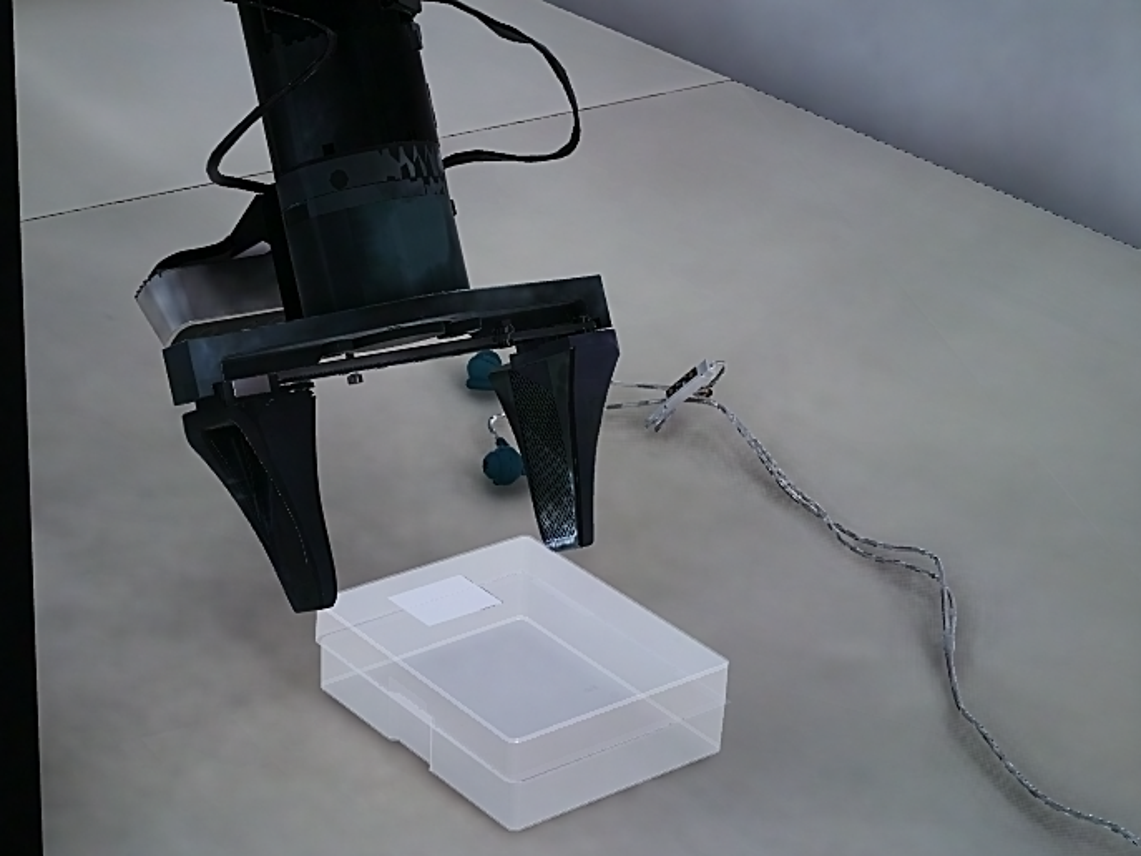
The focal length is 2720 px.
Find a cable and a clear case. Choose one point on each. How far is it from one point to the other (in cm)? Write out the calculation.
Cable: pixel (1018, 777), depth ≈ 87.6 cm
Clear case: pixel (499, 630), depth ≈ 88.9 cm
Gap in the image plane ≈ 17.4 cm
Depth gap = 88.9 − 87.6 = 1.3 cm
Straight-line distance = √(gap in the image plane² + depth gap²) = √(17.4² + 1.3²) = 17.4 cm
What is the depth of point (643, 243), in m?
1.31
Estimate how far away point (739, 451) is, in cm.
110.2
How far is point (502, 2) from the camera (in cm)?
166.2
